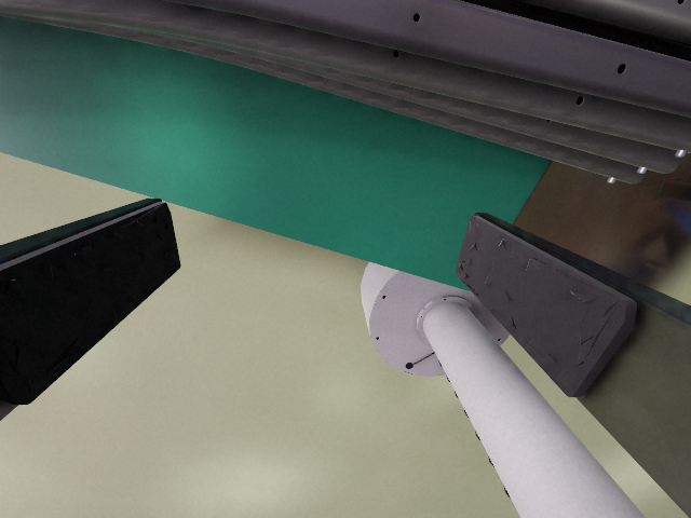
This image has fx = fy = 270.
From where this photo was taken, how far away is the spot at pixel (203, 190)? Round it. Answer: It's 25 cm away.
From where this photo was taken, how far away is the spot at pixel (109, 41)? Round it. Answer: It's 20 cm away.
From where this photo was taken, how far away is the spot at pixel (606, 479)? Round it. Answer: It's 40 cm away.
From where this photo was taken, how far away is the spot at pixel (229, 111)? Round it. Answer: It's 22 cm away.
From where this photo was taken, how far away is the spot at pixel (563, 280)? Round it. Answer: It's 5 cm away.
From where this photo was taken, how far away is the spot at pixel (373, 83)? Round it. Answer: It's 20 cm away.
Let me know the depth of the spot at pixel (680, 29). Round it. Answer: Estimated at 17 cm.
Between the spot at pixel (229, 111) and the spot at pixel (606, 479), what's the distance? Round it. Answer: approx 69 cm
